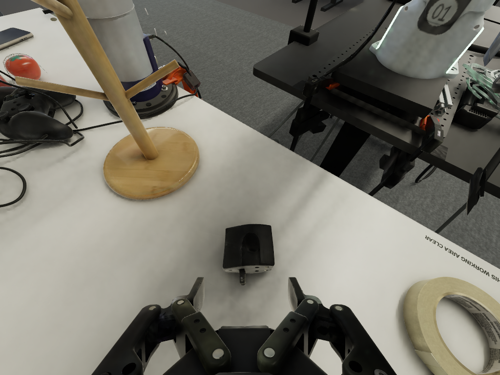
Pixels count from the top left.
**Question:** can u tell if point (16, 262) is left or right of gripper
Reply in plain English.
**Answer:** In the photo, point (16, 262) is found to the left of the gripper.

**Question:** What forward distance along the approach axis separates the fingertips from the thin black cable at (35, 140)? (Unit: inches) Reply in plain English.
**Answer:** Moving straight along its axis, the tool tip reaches the level of the thin black cable at (35, 140) after 4.5 in.

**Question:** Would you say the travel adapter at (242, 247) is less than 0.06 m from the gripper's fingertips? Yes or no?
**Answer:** Yes

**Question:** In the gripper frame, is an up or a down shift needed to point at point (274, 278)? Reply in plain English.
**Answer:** In the tool frame, pointing straight at point (274, 278) requires the gripper to move down.

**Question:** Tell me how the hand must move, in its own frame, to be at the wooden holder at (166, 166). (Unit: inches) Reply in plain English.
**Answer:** Measured from the fingertips in the gripper frame, the wooden holder at (166, 166) lies 5.6 in to the left, 4.9 in up and 5.8 in forward.

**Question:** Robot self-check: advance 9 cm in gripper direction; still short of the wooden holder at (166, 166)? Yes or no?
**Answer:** Yes

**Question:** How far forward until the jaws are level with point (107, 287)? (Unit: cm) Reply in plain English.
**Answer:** The remaining forward travel before the fingers are even with point (107, 287) is 5.3 cm.

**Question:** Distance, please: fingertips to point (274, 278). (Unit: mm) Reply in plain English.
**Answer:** Measured from the fingertips, point (274, 278) is 80 mm away.

